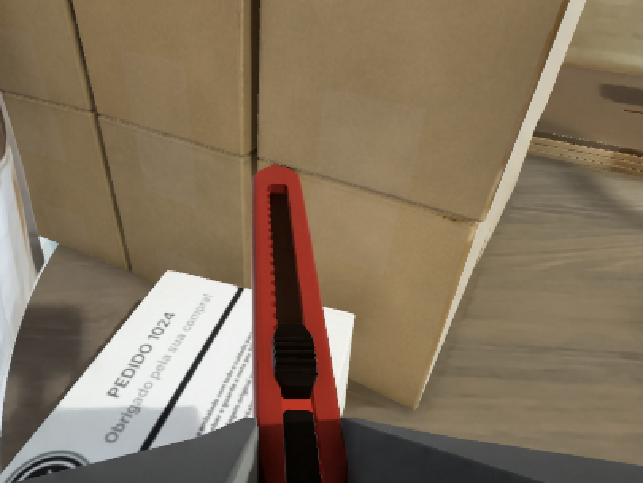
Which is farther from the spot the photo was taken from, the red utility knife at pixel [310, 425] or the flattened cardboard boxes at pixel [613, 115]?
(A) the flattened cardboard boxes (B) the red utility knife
(A) the flattened cardboard boxes
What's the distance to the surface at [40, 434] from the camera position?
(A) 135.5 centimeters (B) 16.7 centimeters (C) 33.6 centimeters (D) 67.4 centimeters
(B) 16.7 centimeters
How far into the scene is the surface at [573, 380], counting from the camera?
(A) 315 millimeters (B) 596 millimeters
(A) 315 millimeters
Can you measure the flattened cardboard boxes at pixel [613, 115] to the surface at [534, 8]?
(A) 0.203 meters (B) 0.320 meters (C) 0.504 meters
(C) 0.504 meters
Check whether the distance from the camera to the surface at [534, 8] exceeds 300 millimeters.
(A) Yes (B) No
(B) No
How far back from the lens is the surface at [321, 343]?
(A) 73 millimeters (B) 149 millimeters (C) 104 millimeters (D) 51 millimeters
(C) 104 millimeters
